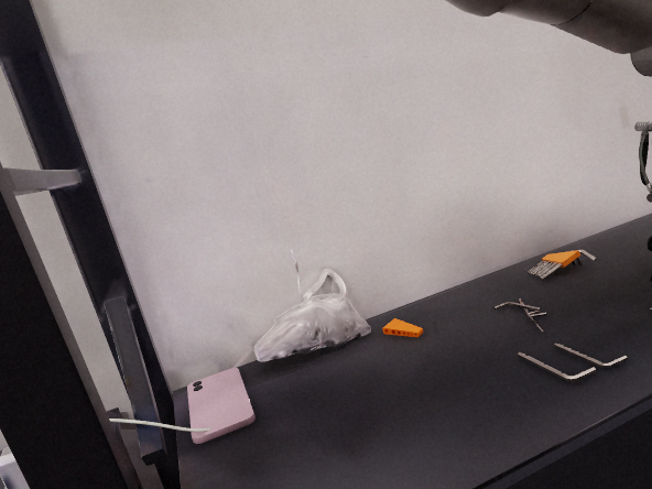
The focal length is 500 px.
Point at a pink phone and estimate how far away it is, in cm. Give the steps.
Location: (218, 411)
Endpoints: (189, 415), (247, 394)
Size in pixels = √((247 - 189)² + (415 - 394)²) = 62 px
Real size ≈ 6.9 cm
Distance = focal length · real size / size in pixels = 500 · 6.9 / 62 = 55.6 cm
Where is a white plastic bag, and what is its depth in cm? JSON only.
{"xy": [345, 323], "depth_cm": 68.9}
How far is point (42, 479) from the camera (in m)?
0.260
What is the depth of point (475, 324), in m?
0.668
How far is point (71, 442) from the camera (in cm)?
26.1
